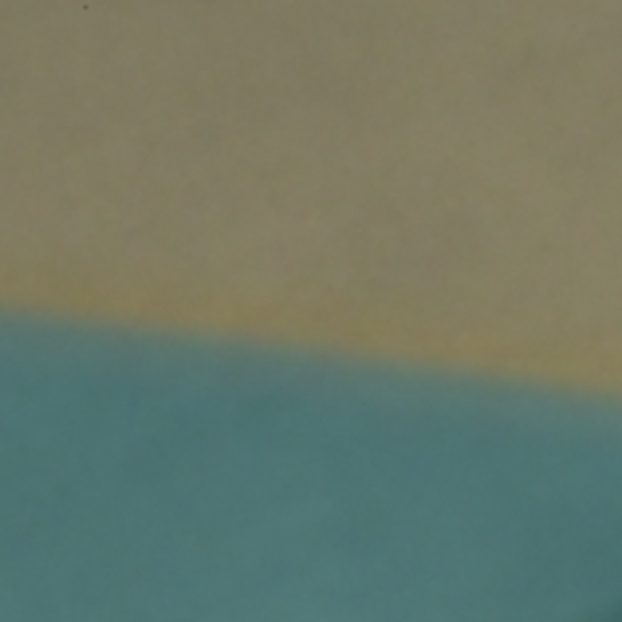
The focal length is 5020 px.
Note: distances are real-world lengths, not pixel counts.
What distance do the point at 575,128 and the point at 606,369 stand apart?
31 mm

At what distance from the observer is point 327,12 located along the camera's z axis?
1.884 ft

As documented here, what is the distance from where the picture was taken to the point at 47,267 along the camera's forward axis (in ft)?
1.82

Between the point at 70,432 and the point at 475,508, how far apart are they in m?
0.04

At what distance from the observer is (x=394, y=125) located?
1.861ft

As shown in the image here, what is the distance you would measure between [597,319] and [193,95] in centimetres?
5.3

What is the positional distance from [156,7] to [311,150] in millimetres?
26

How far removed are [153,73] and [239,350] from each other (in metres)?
0.04

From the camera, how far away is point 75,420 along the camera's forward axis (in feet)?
1.79

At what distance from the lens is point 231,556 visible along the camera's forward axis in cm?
53.9

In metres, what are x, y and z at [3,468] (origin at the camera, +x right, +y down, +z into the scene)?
(-0.033, 0.017, 0.543)

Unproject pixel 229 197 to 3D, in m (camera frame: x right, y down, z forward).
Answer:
(-0.009, -0.013, 0.561)

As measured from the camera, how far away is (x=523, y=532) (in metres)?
0.54

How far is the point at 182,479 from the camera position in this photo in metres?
0.54

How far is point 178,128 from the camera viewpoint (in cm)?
56.6

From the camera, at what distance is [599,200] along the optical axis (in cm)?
56.3

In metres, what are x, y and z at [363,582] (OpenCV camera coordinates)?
(0.006, 0.029, 0.538)
